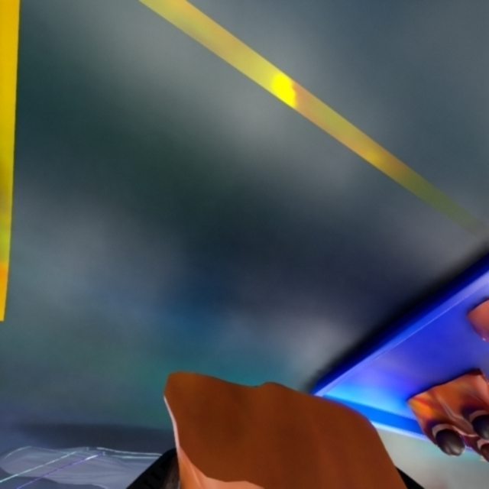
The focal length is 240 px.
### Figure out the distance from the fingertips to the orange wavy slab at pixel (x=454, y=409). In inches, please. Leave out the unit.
8.5

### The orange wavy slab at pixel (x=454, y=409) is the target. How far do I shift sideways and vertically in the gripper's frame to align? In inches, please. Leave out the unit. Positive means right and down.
6.9, 3.7

